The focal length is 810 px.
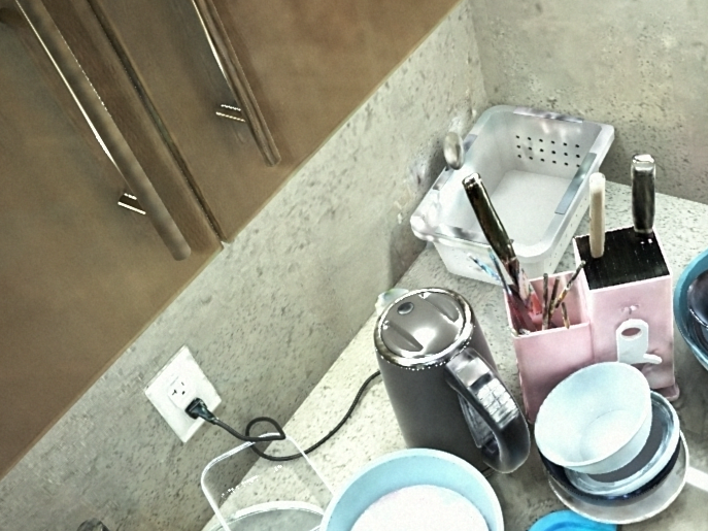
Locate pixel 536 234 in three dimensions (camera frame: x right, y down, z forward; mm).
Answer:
(303, -51, 1329)

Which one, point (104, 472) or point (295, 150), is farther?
point (104, 472)

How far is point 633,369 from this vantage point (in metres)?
0.956

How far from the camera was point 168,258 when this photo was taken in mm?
562

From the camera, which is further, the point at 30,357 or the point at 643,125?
the point at 643,125

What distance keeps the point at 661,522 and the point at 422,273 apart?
54.9 cm

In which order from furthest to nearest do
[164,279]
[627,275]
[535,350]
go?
1. [535,350]
2. [627,275]
3. [164,279]

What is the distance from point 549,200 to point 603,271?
1.477 ft

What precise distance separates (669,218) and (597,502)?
0.543 m

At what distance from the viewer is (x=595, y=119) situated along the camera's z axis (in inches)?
50.79

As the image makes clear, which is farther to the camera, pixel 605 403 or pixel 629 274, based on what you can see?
pixel 605 403

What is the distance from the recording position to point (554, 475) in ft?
3.122

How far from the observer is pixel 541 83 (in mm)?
1305

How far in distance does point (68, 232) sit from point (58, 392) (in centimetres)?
10.4

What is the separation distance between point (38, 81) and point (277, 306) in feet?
2.255

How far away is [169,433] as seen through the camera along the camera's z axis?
40.34 inches

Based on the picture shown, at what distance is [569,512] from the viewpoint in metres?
0.983

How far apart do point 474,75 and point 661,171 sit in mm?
347

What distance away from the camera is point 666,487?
96.8 cm

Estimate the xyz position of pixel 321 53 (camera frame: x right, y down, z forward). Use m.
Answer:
(-0.025, -0.163, 0.621)

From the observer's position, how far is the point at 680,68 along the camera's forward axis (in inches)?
44.32

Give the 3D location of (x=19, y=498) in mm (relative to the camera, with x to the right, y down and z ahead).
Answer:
(-349, 243, 877)

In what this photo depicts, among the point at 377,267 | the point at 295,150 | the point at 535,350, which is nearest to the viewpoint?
the point at 295,150
